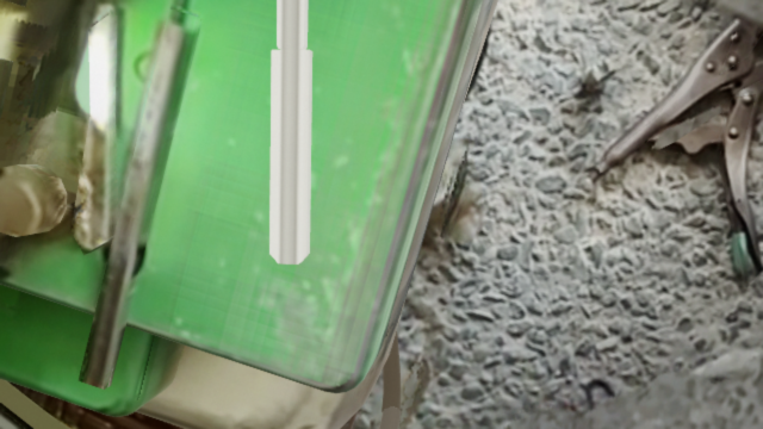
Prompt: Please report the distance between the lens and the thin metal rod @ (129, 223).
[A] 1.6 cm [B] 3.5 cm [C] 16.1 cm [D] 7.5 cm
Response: C

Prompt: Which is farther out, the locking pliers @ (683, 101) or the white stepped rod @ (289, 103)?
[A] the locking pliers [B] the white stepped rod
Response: A

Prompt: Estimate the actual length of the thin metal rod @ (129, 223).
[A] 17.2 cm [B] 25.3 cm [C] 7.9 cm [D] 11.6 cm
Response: C

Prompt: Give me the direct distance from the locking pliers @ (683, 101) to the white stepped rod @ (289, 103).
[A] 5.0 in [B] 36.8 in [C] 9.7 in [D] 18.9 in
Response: D

